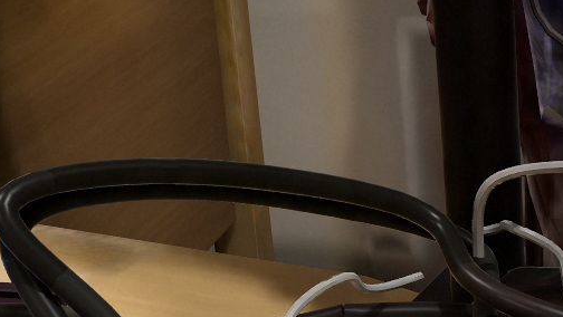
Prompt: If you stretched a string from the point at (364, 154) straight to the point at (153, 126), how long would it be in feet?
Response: Roughly 2.1 ft.

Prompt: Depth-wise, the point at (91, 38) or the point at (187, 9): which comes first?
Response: The point at (91, 38).

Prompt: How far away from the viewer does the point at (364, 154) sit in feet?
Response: Roughly 6.9 ft from the viewpoint.

